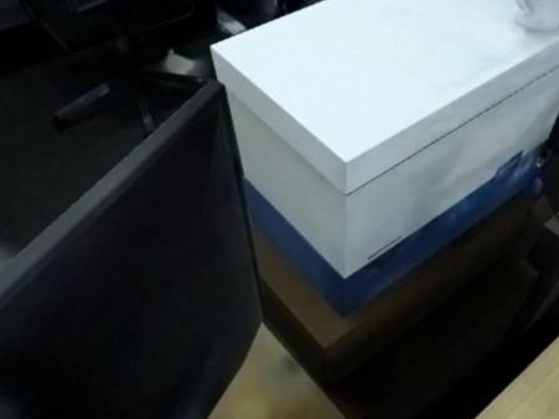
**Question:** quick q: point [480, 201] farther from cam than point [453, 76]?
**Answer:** yep

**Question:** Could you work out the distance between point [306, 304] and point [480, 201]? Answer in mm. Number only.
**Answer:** 393

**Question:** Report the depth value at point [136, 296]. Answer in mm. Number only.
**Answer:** 359

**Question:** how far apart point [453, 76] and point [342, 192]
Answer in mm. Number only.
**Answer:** 226

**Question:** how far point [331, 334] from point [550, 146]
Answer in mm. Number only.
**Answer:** 1668

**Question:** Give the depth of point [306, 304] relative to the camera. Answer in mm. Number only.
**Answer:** 935

